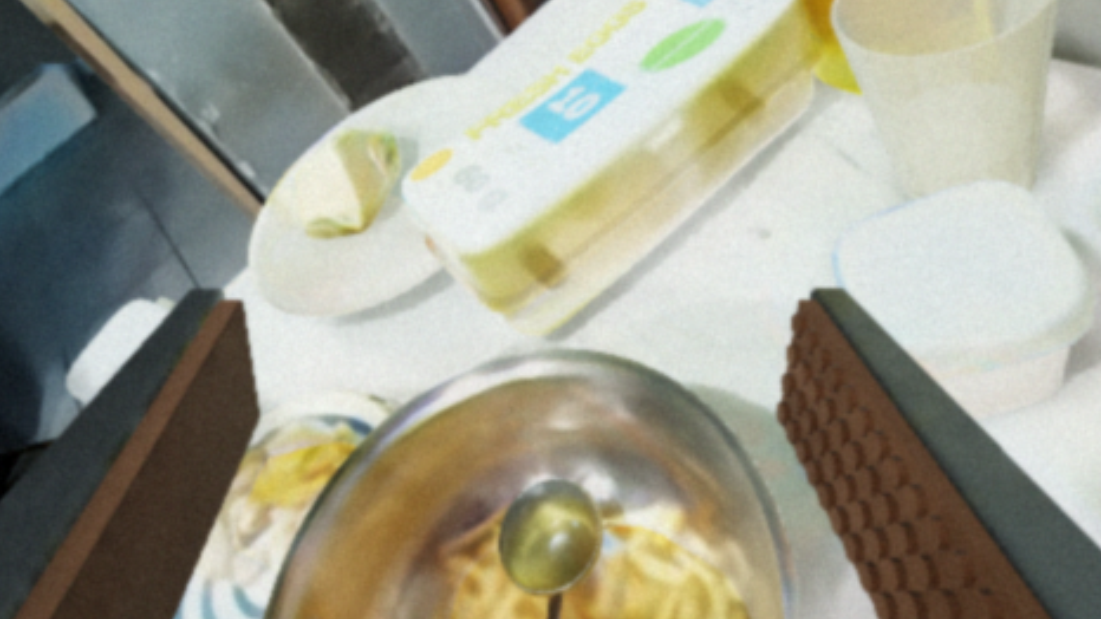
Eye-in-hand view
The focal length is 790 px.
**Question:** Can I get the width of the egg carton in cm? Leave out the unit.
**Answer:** 12.0

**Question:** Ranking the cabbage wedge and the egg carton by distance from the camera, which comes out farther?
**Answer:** cabbage wedge

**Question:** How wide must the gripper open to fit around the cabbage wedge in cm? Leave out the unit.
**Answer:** 8.0

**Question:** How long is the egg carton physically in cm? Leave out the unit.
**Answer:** 24.8

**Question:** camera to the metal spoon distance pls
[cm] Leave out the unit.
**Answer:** 37.6

